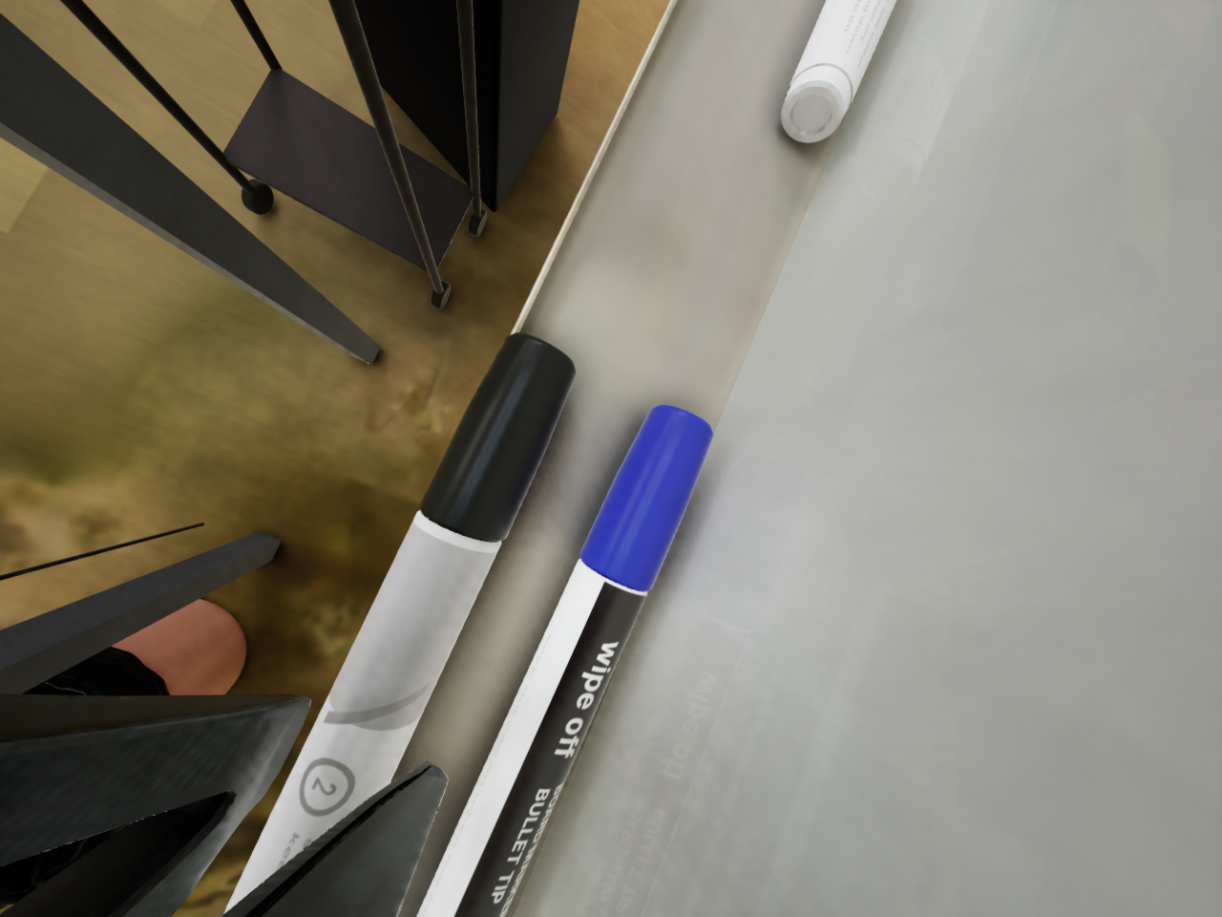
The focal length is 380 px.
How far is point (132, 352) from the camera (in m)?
0.670
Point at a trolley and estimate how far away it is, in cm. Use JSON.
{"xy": [325, 174], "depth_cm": 63.4}
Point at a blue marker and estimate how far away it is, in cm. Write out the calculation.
Pixel: (502, 805)
Edges: (497, 737), (569, 769)
Size in the image = sqrt((569 - 497)**2 + (769 - 737)**2) = 79 px
True size ~ 1.6 cm
Distance from the camera = focal length * true size / size in the image = 380 * 1.6 / 79 = 7.7 cm
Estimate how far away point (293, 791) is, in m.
0.066
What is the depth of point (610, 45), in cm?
89.7
